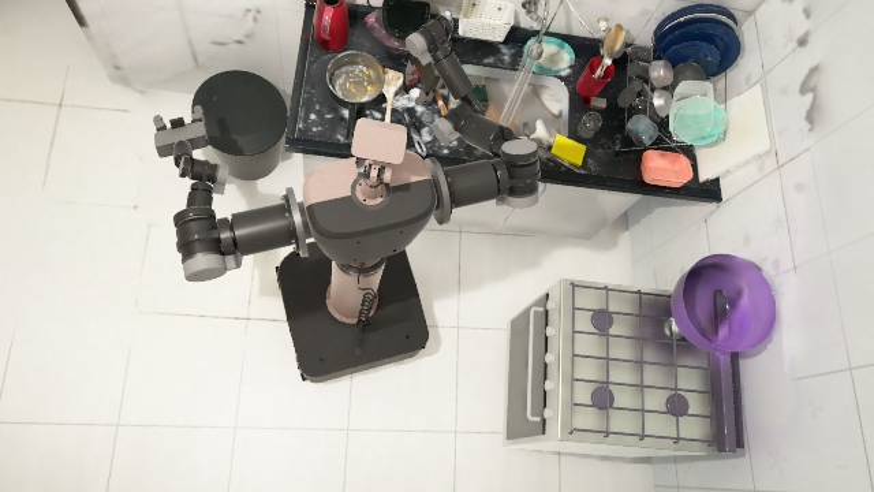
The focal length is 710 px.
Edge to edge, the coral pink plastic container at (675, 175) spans 0.2 m.
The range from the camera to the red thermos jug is 2.2 m.
